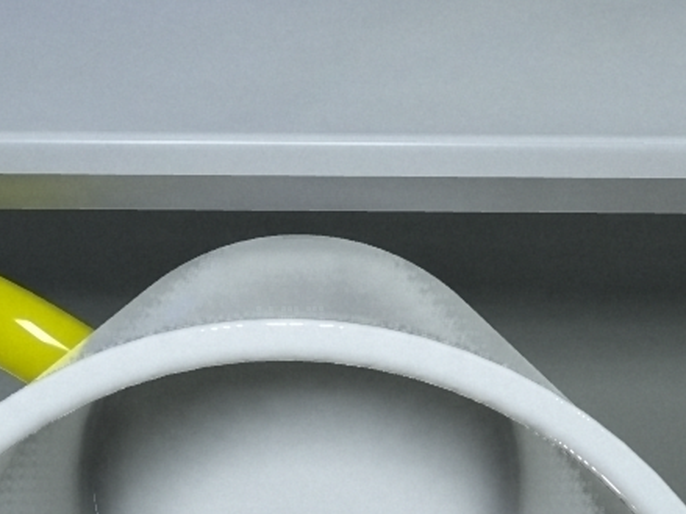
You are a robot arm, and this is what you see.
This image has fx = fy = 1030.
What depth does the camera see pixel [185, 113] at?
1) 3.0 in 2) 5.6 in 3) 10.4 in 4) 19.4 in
2)

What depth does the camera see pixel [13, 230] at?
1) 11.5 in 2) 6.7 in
1)

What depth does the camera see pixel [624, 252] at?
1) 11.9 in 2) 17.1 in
1)

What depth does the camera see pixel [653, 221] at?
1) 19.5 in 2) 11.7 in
2)

